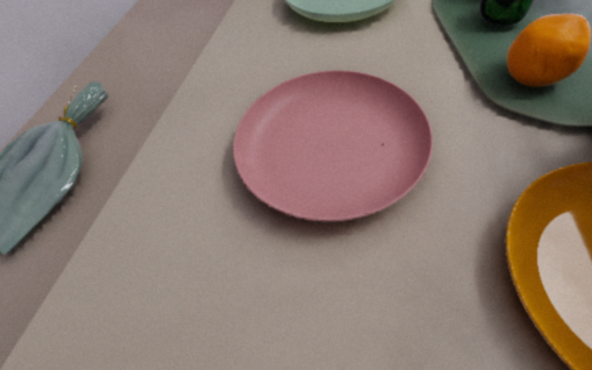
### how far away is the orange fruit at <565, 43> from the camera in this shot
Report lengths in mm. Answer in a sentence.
Seen from the camera, the orange fruit at <565, 43> lies at a depth of 271 mm.

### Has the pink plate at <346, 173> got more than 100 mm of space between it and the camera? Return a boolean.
true

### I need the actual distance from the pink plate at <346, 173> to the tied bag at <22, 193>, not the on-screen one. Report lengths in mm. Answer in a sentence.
Measured point to point, the pink plate at <346, 173> and the tied bag at <22, 193> are 316 mm apart.

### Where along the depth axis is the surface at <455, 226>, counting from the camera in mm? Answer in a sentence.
The depth at the surface at <455, 226> is 252 mm.

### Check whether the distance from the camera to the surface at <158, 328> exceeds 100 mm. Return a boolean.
true

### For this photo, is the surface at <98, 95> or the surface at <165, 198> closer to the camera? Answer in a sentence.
Of the surface at <98, 95> and the surface at <165, 198>, the lower depth value goes to the surface at <165, 198>.

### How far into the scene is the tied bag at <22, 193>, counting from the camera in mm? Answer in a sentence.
The tied bag at <22, 193> lies at roughly 307 mm from the camera.

